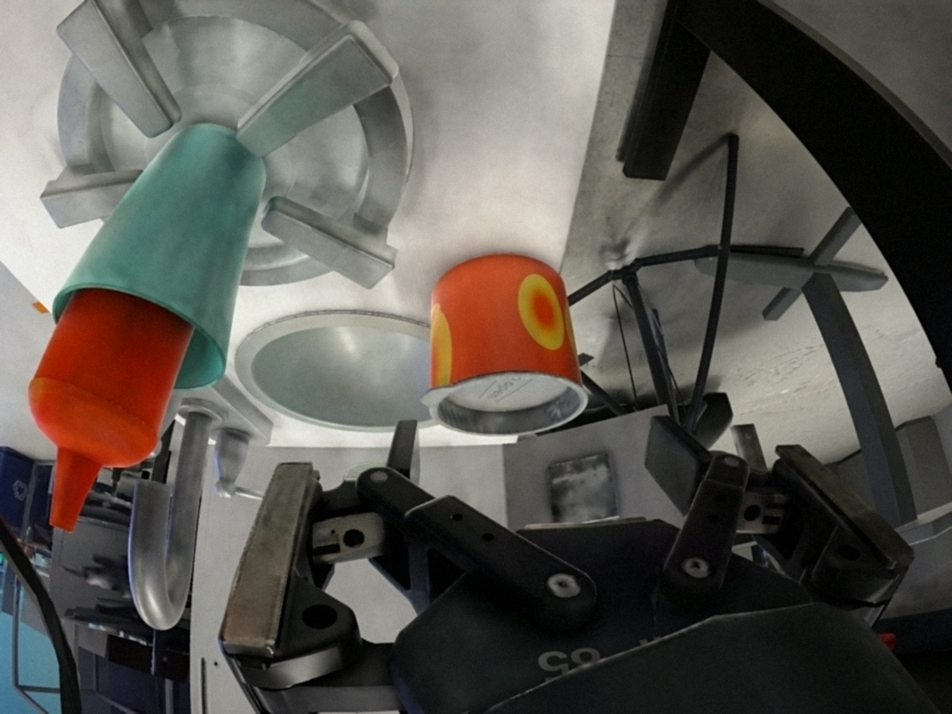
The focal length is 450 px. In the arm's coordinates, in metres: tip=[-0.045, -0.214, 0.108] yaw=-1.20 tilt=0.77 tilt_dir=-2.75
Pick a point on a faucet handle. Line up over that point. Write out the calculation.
Faucet handle: pixel (227, 453)
Going straight down, the gripper lands at: (525, 373)
Gap right in the picture ≈ -0.201 m
Gap up in the picture ≈ -0.146 m
Picture right, in the arm's axes = (cos(yaw), sin(yaw)) = (cos(-1.20), sin(-1.20)) = (0.362, -0.932)
Picture up, in the arm's axes = (-sin(yaw), cos(yaw)) = (0.932, 0.362)
Move = gap right × picture right + gap up × picture up = -0.201 × (0.362, -0.932) + (-0.146) × (0.932, 0.362) = (-0.209, 0.134) m
New position = tip + move = (-0.045, -0.214) + (-0.209, 0.134) = (-0.254, -0.080) m
Length of the move = √((-0.209)² + 0.134²) = 0.248 m
Lined up before the move (within 0.02 m)? 0.248 ≥ 0.02, so no
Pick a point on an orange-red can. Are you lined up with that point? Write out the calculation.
Orange-red can: pixel (485, 296)
Going straight down, the gripper lands at: (525, 373)
Gap right in the picture ≈ -0.016 m
Gap up in the picture ≈ 0.020 m
Picture right, in the arm's axes = (cos(yaw), sin(yaw)) = (cos(-1.20), sin(-1.20)) = (0.362, -0.932)
Picture up, in the arm's axes = (-sin(yaw), cos(yaw)) = (0.932, 0.362)
Move = gap right × picture right + gap up × picture up = -0.016 × (0.362, -0.932) + 0.020 × (0.932, 0.362) = (0.013, 0.022) m
New position = tip + move = (-0.045, -0.214) + (0.013, 0.022) = (-0.032, -0.192) m
Length of the move = √(0.013² + 0.022²) = 0.026 m
Lined up (within 0.02 m)? 0.026 ≥ 0.02, so no
